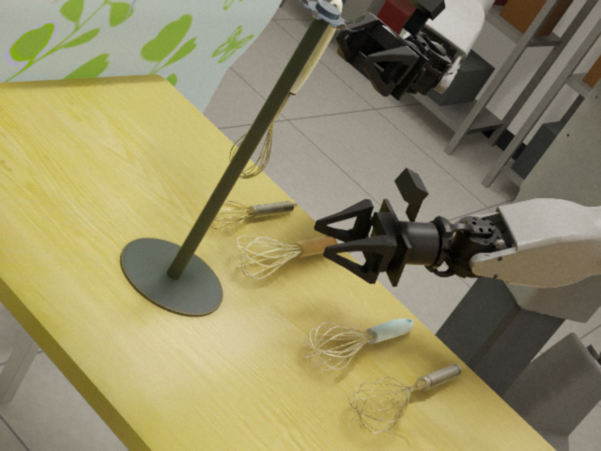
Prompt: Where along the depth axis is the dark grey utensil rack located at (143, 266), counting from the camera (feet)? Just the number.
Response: 4.5

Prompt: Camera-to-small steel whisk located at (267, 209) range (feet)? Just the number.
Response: 5.3

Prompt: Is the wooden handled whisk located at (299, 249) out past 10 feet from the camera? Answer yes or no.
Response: no

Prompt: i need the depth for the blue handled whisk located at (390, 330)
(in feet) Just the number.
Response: 5.0

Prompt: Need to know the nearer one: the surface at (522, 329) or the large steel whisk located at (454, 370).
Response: large steel whisk located at (454, 370)

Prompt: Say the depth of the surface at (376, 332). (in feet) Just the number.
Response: 4.9

